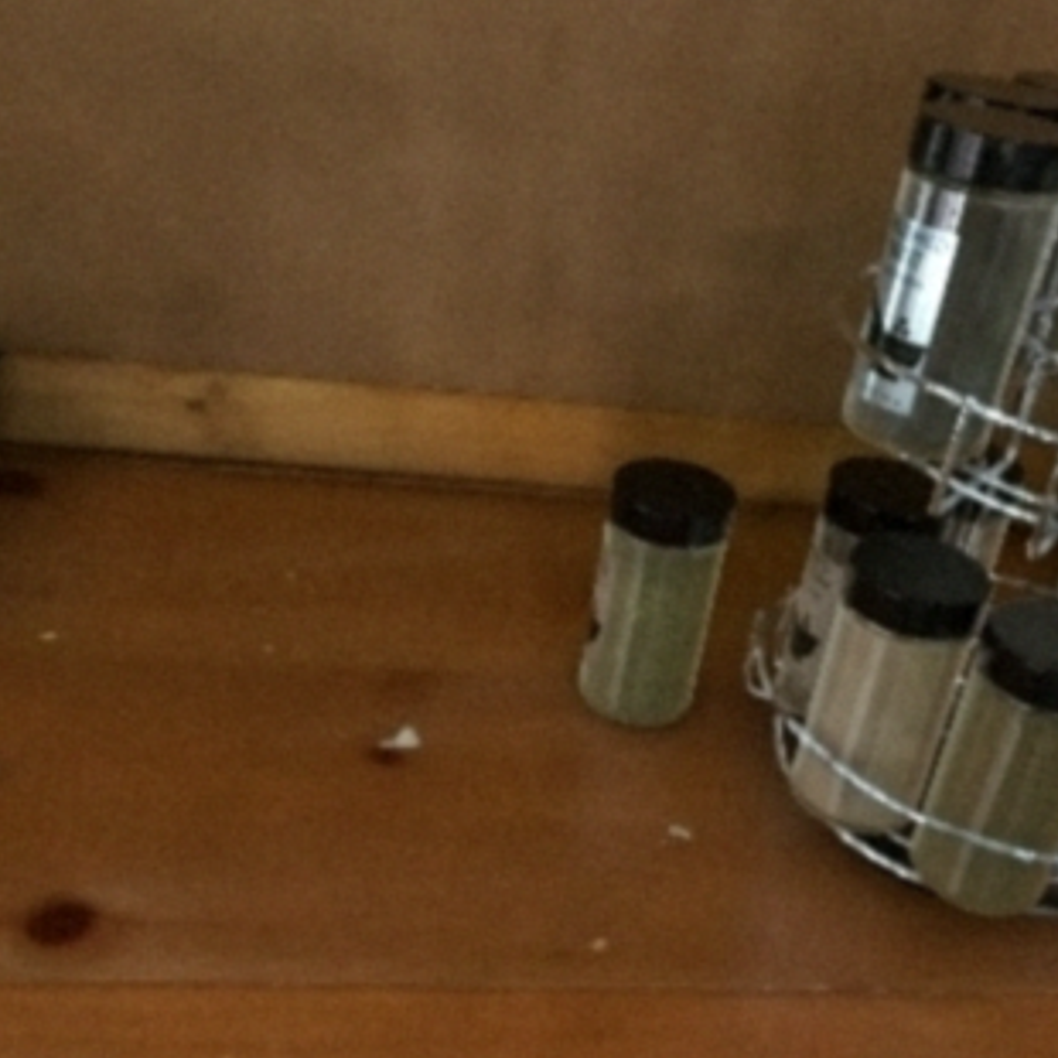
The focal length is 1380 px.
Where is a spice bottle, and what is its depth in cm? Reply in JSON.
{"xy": [643, 612], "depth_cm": 48.5}
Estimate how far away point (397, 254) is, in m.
0.60
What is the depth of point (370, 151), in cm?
57.9
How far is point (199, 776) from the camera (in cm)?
45.4
